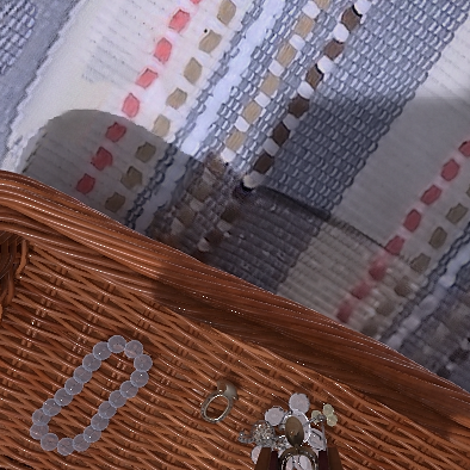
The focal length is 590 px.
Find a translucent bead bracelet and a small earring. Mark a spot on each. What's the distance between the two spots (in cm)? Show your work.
Translucent bead bracelet: at (48, 444), depth ~ 27.0 cm
Small earring: at (222, 390), depth ~ 26.0 cm
Offset across the image ~ 8.5 cm
Depth offset = 27.0 - 26.0 = 1.0 cm
Straight-line distance = sqrt(offset across the image**2 + depth offset**2) = sqrt(8.5**2 + 1.0**2) = 8.6 cm
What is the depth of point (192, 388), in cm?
27.3
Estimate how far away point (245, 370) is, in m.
0.269
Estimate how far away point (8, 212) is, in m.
0.190
